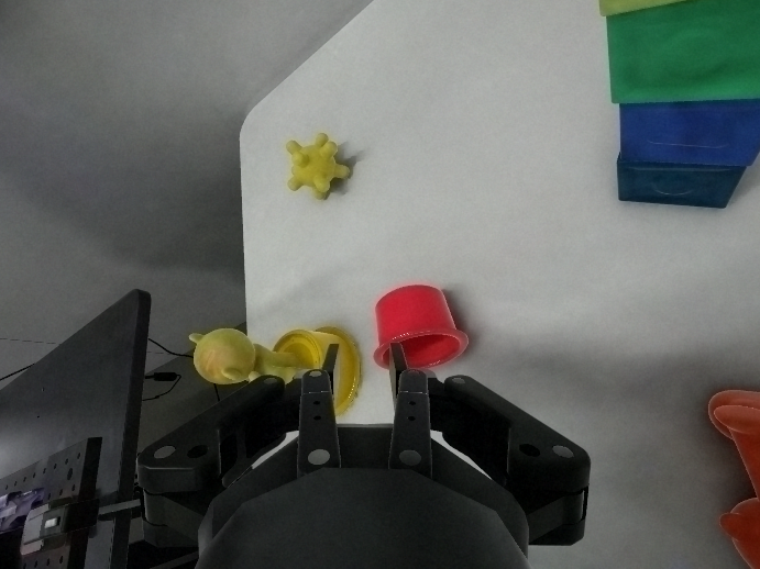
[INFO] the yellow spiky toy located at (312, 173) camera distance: 0.386 m
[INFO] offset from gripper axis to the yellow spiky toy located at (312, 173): Left by 0.058 m and up by 0.123 m
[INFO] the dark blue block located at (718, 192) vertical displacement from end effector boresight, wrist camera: Up by 0.094 m
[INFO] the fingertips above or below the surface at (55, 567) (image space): Above
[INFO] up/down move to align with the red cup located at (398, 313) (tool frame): Up by 0.011 m
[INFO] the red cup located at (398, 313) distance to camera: 0.252 m
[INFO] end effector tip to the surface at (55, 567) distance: 0.340 m
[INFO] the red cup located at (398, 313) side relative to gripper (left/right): Right
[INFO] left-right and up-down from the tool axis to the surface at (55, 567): Left by 0.257 m and down by 0.211 m
